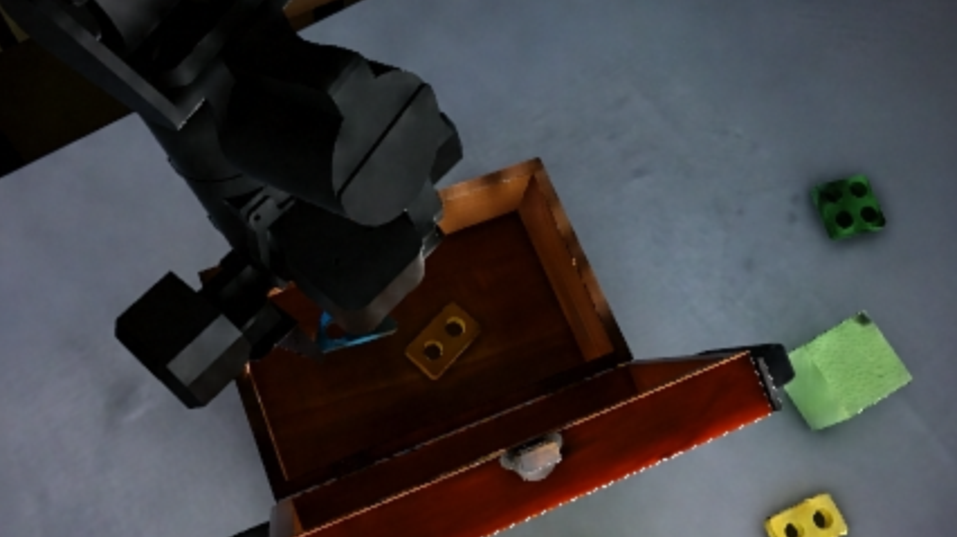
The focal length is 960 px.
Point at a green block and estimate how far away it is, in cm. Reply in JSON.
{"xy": [832, 365], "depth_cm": 58.1}
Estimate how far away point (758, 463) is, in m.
0.608
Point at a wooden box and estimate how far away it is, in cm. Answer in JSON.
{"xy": [551, 410], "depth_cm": 53.2}
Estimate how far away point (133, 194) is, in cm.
63.2
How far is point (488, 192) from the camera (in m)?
0.592
